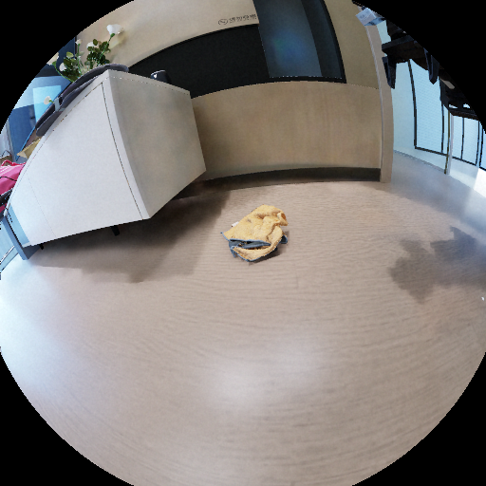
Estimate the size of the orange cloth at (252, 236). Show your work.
Real span ≈ 13.2 cm
Opposite edges: (230, 250), (285, 217)
Apparent span = √((285 - 230)² + (250 - 217)²) = 64 px
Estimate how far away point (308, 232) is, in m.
0.374
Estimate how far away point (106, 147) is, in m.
0.234
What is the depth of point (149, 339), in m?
0.219
